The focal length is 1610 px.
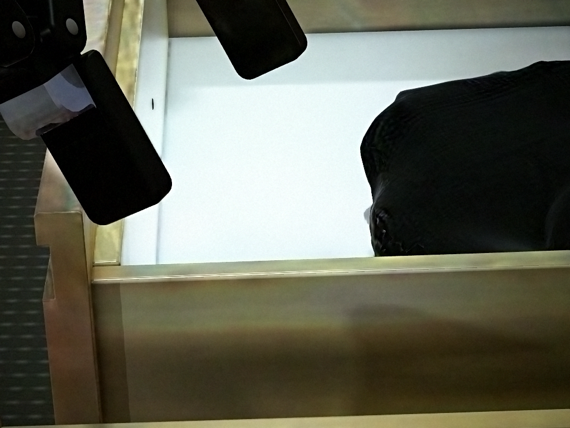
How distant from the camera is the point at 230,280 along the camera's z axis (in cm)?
67.2

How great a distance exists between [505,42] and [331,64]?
138mm

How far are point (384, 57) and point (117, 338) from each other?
0.570 metres

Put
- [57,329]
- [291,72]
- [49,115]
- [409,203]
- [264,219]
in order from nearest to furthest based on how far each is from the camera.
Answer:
[49,115], [57,329], [409,203], [264,219], [291,72]

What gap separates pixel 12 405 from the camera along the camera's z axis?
1.763 meters

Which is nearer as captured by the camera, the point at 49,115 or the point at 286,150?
the point at 49,115

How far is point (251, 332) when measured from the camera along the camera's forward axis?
2.248 ft

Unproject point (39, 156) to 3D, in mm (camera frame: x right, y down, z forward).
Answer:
(-345, -80, 2268)

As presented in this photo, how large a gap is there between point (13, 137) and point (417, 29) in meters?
1.180

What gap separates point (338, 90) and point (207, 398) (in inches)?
19.48

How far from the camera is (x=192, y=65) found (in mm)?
1201

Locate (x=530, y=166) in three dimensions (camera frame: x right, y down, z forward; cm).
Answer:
(13.6, -2.6, 89.5)

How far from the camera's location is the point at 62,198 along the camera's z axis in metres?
0.653

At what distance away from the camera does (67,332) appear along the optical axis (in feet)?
2.205

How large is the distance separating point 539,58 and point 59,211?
0.636m

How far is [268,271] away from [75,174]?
0.303 metres

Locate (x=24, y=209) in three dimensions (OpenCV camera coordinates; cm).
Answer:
(-34.5, -0.6, 213.9)

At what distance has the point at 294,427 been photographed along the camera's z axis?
578 mm

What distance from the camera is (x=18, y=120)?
14.12 inches

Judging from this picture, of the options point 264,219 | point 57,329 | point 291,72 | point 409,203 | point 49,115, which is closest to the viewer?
point 49,115

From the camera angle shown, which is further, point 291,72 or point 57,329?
point 291,72

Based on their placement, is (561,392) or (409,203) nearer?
(561,392)

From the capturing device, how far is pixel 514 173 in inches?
35.10
